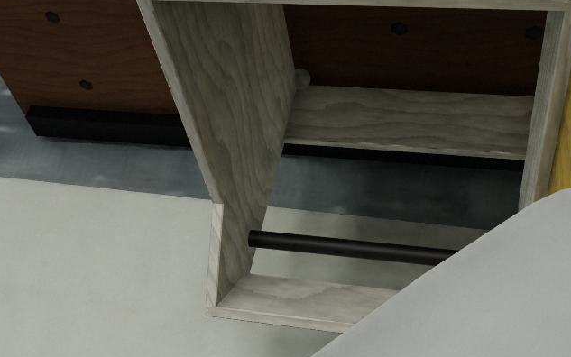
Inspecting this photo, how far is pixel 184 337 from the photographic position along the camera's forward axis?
263mm

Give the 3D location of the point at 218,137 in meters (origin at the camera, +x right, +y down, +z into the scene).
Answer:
(-0.016, -0.010, 0.194)

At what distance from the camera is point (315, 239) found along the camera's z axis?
222 mm

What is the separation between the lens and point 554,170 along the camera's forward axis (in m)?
0.164

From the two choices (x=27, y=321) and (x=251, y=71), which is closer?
(x=251, y=71)

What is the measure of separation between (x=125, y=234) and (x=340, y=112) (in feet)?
0.309

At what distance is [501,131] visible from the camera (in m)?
0.245

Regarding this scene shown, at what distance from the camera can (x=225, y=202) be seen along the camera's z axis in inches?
7.98

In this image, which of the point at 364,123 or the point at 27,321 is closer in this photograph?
the point at 364,123

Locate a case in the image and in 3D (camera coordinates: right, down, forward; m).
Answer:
(226, 100), at (-0.015, -0.019, 0.197)

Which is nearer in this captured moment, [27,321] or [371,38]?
[371,38]

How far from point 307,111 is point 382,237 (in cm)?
5.2

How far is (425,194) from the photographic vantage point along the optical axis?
283 millimetres

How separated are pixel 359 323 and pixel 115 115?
0.290 meters

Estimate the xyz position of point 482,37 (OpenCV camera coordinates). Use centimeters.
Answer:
(6.0, -4.3, 24.2)

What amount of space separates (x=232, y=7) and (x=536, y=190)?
0.085m

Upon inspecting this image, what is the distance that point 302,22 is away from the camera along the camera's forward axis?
0.252m

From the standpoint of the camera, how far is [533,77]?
0.250m
